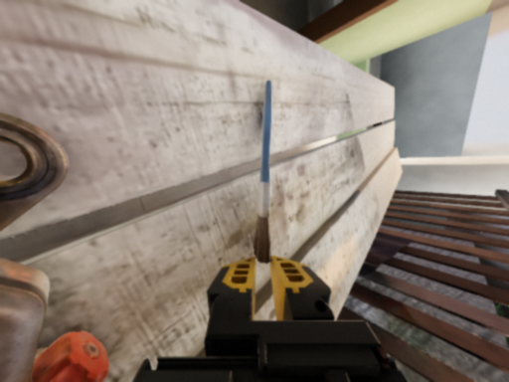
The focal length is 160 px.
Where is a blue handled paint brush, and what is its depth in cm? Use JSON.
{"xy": [259, 252], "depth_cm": 14.6}
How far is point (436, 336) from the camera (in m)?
0.370
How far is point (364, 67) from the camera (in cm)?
144.3
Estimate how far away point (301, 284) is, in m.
0.097
